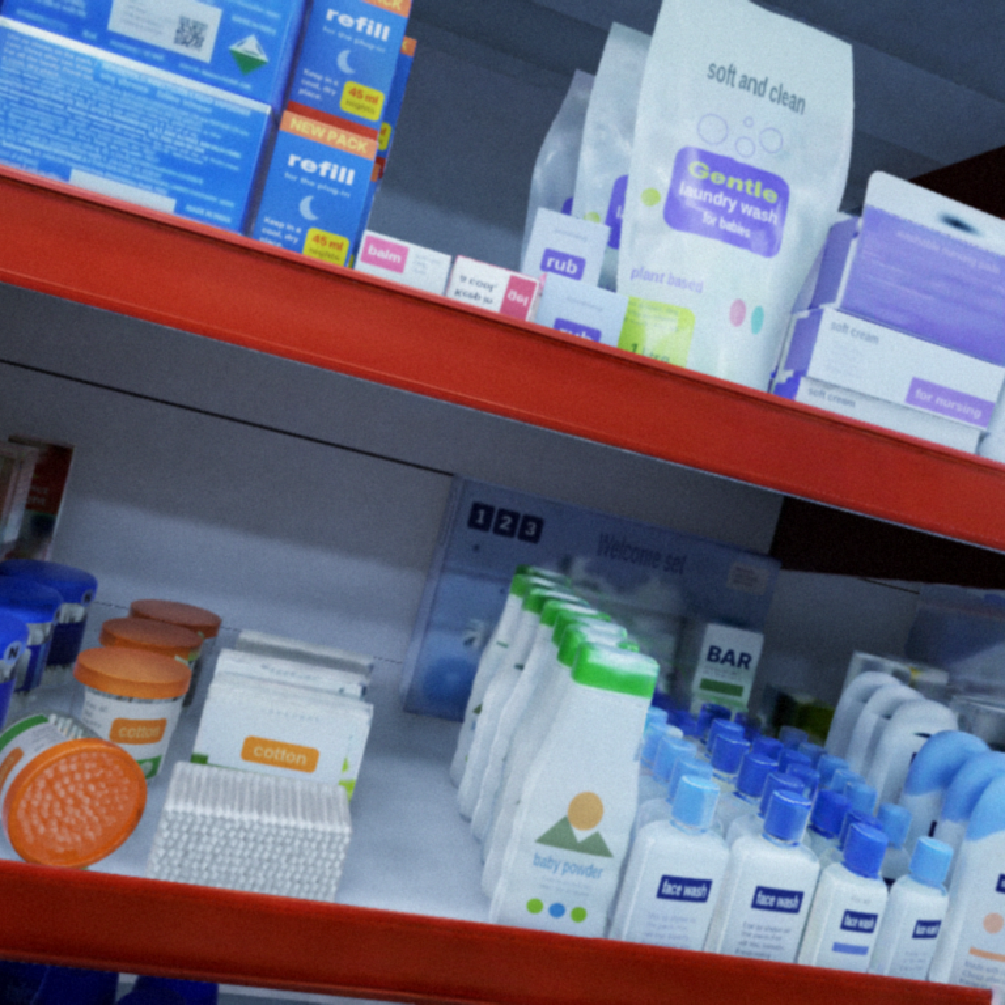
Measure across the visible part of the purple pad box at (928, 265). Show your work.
Physical size ≈ 8.2 cm
Edge pixels: (908, 335), (949, 199)
Size in pixels = √((949 − 908)² + (335 − 199)²) = 142 px
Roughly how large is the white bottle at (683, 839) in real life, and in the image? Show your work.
Physical size ≈ 9.9 cm
Edge pixels: (654, 944), (702, 777)
Size in pixels = √((702 − 654)² + (944 − 777)²) = 174 px
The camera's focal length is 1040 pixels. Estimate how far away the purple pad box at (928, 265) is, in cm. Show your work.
Distance = focal length × physical size / size in pixels = 1040 × 8.2 / 142 = 60.1 cm
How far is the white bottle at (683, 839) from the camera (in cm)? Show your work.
Distance = focal length × physical size / size in pixels = 1040 × 9.9 / 174 = 59.2 cm
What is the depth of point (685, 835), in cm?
60.1
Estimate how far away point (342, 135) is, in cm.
50.8
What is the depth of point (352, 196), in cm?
51.2
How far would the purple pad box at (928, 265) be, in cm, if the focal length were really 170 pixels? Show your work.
Distance = focal length × physical size / size in pixels = 170 × 8.2 / 142 = 9.8 cm
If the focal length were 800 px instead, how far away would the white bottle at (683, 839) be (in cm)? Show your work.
Distance = focal length × physical size / size in pixels = 800 × 9.9 / 174 = 45.5 cm
